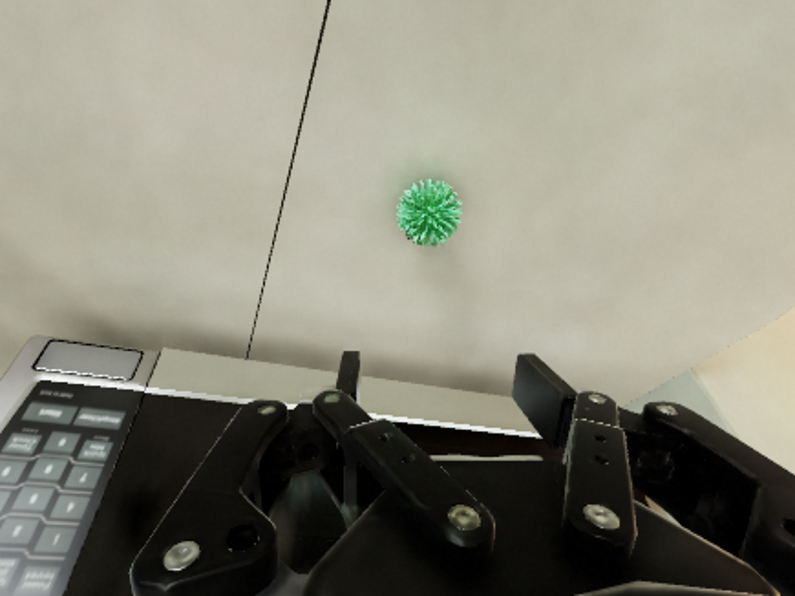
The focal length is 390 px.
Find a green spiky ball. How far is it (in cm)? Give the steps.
Location: (434, 216)
Opposite edges: (429, 179), (429, 246)
Size in the image = 246 - 179 = 67 px
Real size: about 4.0 cm
Distance from the camera = focal length * real size / size in the image = 390 * 4.0 / 67 = 23.3 cm
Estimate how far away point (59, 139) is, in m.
0.21
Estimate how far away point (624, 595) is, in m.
0.04
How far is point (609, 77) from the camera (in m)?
0.20
